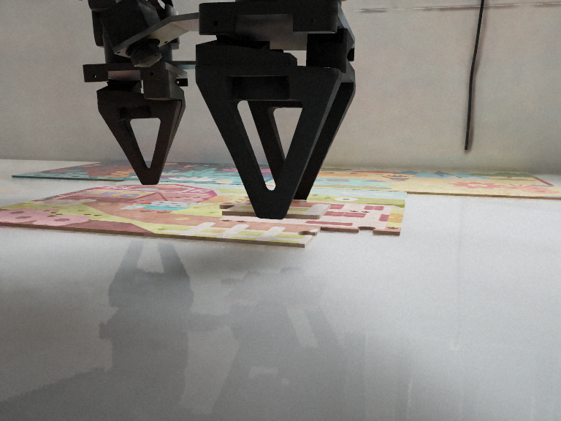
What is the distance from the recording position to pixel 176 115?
0.443 meters

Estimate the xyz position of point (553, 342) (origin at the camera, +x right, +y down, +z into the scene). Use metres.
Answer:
(0.092, 0.044, 0.172)

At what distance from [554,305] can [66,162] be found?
0.779m

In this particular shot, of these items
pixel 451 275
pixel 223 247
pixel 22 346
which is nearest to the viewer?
pixel 22 346

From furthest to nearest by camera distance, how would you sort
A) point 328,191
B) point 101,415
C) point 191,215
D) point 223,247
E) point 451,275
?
point 328,191
point 191,215
point 223,247
point 451,275
point 101,415

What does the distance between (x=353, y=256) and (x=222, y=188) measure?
0.259 meters

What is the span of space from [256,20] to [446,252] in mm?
161

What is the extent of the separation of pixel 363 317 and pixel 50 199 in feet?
1.131

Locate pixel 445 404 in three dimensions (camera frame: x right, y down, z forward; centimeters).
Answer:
(4.4, 5.1, 13.4)

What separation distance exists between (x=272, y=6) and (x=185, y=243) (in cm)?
14.4

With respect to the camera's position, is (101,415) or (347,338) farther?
(347,338)

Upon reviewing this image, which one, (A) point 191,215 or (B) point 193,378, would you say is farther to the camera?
(A) point 191,215

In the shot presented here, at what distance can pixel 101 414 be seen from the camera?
12.9 centimetres

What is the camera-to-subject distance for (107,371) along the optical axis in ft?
0.495

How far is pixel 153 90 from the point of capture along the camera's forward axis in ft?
1.313

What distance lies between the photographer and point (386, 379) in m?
0.147

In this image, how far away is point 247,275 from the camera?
0.242m

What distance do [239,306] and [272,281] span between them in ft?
0.111

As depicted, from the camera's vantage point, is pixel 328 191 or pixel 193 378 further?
pixel 328 191

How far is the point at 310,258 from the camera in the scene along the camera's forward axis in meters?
0.273

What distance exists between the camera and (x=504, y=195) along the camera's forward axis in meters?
0.482

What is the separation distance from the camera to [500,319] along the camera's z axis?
191 millimetres

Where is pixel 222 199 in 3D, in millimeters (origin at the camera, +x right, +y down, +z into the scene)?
(-51, -10, 449)
